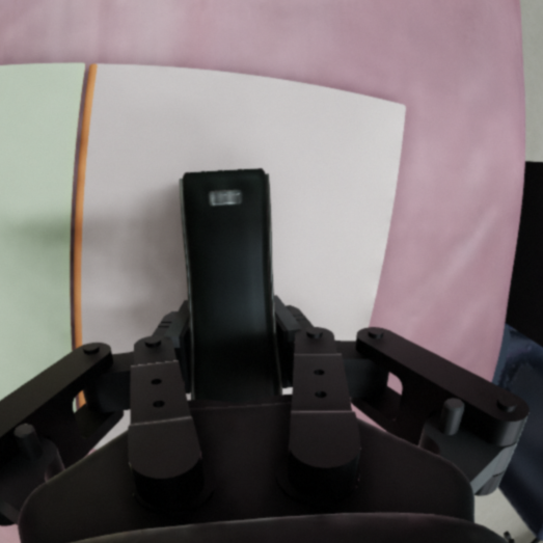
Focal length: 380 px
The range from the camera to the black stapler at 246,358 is 4.8in.
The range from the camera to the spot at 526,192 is 10.7in.
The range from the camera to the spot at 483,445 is 2.8in.
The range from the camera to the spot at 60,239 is 6.4in.
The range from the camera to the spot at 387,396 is 4.5in.
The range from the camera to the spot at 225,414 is 3.2in.
